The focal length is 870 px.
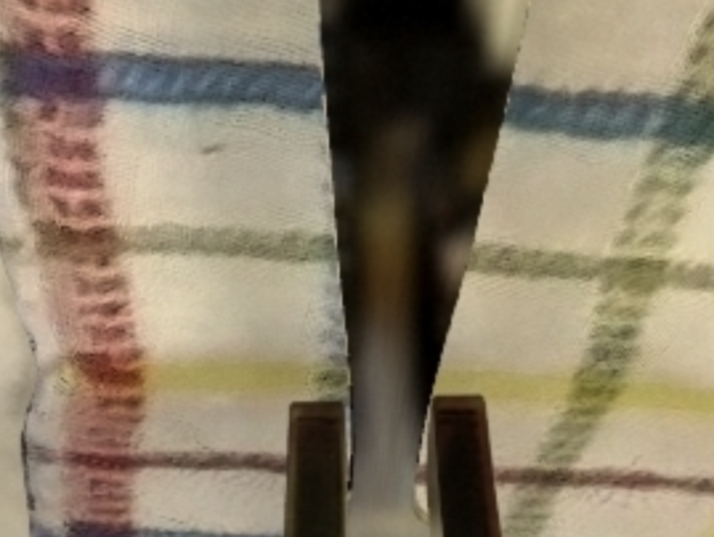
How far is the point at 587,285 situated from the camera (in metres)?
0.14

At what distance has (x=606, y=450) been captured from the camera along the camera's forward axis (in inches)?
6.69

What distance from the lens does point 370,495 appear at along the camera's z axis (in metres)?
0.13

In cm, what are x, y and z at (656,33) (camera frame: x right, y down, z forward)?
(3.8, -3.0, 10.6)

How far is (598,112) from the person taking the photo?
4.52 inches

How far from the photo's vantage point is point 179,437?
159 millimetres

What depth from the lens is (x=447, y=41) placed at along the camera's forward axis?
0.251ft

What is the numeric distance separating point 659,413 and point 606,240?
0.05 metres

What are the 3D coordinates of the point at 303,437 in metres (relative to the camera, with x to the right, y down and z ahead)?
(-0.007, 0.021, 0.116)

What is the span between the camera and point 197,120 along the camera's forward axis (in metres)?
0.11

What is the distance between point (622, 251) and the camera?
0.13 metres

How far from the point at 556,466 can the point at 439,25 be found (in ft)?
0.39

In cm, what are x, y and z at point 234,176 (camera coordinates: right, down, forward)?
(-1.7, -1.3, 12.0)

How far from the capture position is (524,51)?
10.8cm
